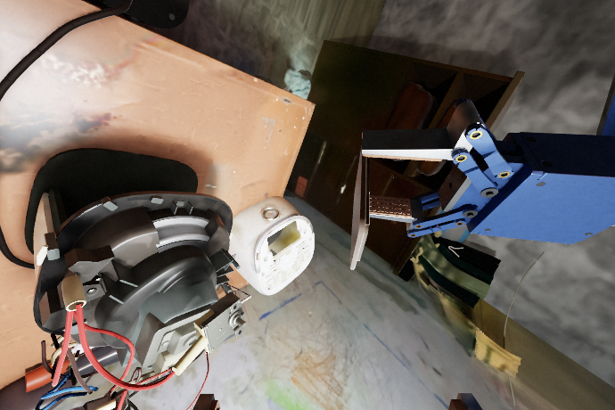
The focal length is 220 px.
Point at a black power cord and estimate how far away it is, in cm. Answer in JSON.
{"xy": [68, 26], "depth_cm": 23.7}
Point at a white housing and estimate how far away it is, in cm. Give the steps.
Position in the image: (252, 225)
Edges: (239, 273), (300, 213)
Span in the image = sqrt((300 - 239)^2 + (273 - 213)^2) = 86 px
Real span: about 21.5 cm
Depth = focal length * real span / span in the image = 220 * 21.5 / 86 = 55.0 cm
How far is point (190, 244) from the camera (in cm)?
26.7
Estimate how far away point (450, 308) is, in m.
0.917
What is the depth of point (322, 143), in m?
1.405
